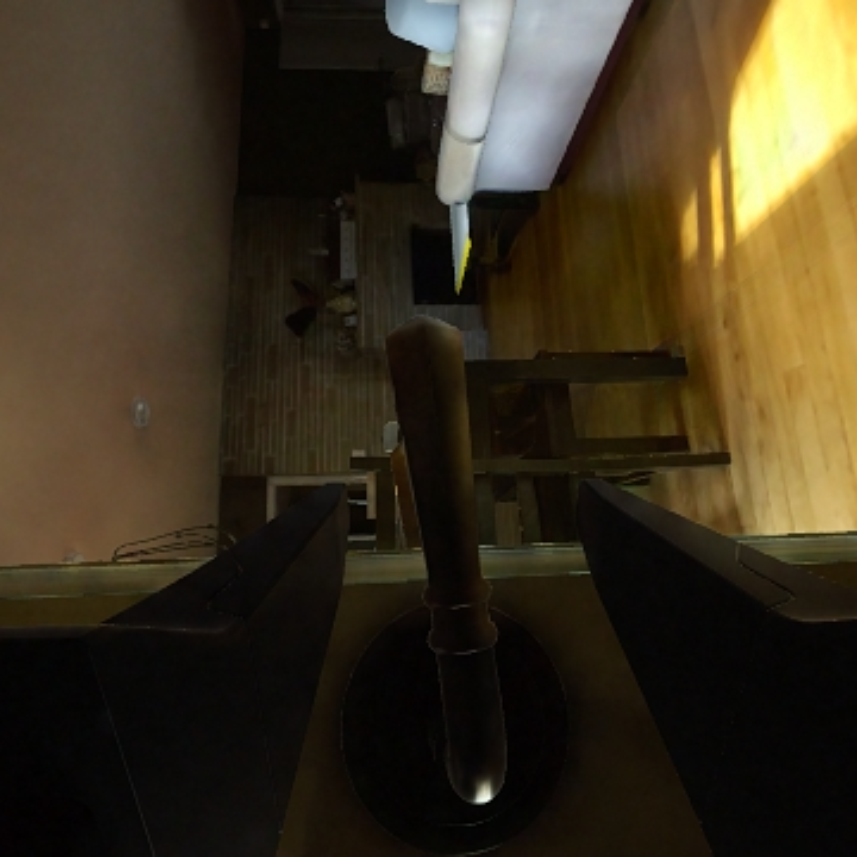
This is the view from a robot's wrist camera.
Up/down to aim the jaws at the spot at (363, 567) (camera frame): down
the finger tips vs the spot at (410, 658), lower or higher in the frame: higher
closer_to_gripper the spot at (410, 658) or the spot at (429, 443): spot at (429, 443)
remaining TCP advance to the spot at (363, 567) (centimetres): 5
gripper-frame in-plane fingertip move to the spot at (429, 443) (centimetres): 1 to the left; 1 up
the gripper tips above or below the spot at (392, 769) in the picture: above
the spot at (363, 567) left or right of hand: left
